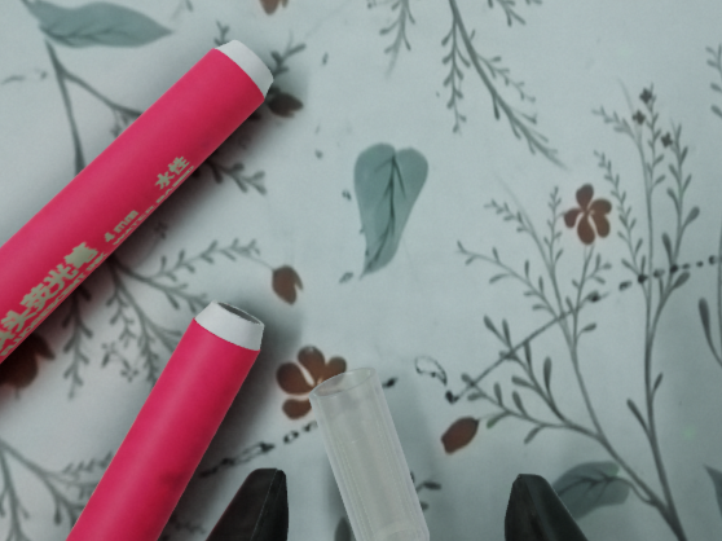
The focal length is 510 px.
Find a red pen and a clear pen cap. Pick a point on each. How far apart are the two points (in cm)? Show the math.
Red pen: pixel (155, 463), depth ≈ 9.3 cm
Clear pen cap: pixel (364, 421), depth ≈ 10.0 cm
Difference across the image ≈ 3.8 cm
Depth difference = 10.0 - 9.3 = 0.7 cm
Distance = sqrt(difference across the image^2 + depth difference^2) = sqrt(3.8^2 + 0.7^2) = 3.9 cm
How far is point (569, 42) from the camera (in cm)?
13.8
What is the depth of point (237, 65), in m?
0.10
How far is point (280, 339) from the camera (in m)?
0.11
